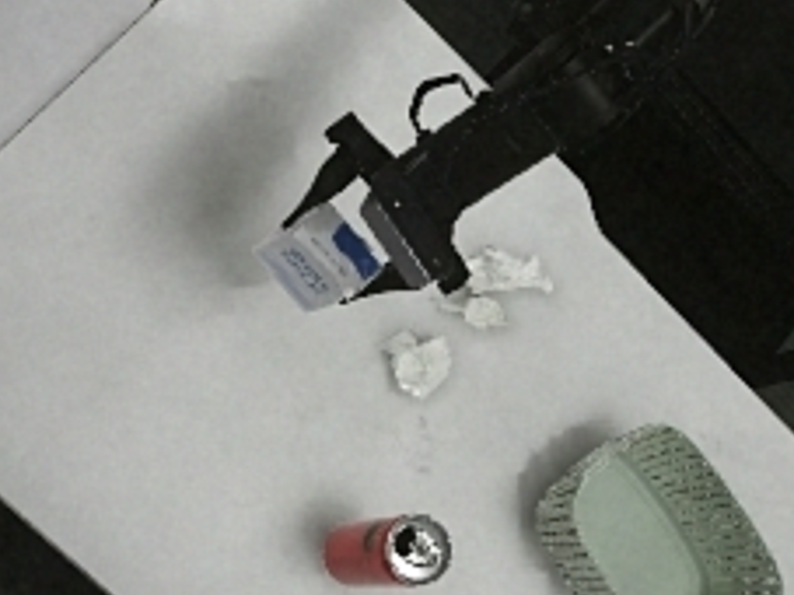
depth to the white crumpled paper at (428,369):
115.7 centimeters.
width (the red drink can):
5.4 centimeters.
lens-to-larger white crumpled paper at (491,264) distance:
119.9 centimeters.
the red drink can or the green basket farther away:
The green basket.
